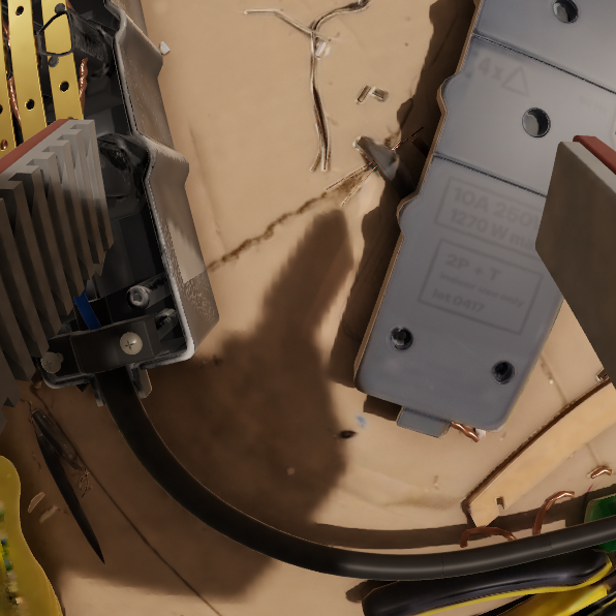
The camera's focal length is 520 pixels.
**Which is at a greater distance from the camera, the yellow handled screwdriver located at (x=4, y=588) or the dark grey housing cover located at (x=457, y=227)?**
The yellow handled screwdriver

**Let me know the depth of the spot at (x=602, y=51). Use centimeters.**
Approx. 10.9 centimeters

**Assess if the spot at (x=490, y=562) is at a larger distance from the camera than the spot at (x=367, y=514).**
No

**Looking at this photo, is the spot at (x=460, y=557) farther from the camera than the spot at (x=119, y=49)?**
Yes

